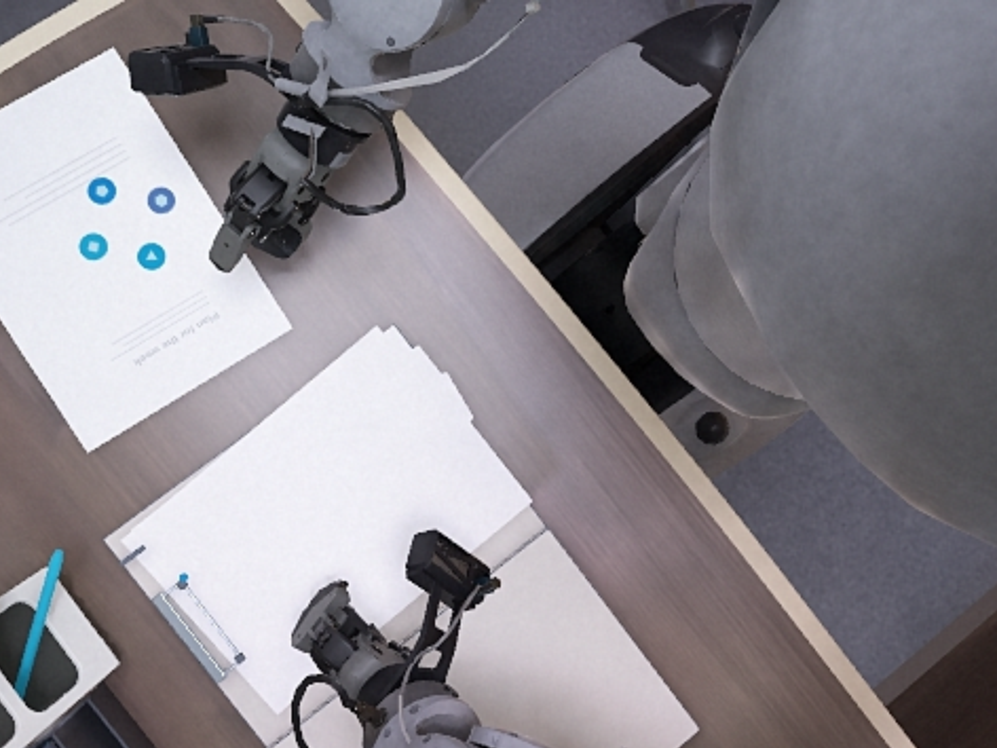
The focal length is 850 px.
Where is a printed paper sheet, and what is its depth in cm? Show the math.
Location: (72, 170)
Edges: (6, 105), (188, 390)
Apparent span = √((188 − 6)² + (390 − 105)²) = 338 px
Real span ≈ 29.7 cm
Distance = focal length × real span / apparent span = 850 × 29.7 / 338 = 74.7 cm
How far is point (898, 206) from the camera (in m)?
0.262
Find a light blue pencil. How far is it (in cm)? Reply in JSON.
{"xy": [53, 573], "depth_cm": 67.2}
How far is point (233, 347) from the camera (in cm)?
77.2
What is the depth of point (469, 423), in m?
0.795
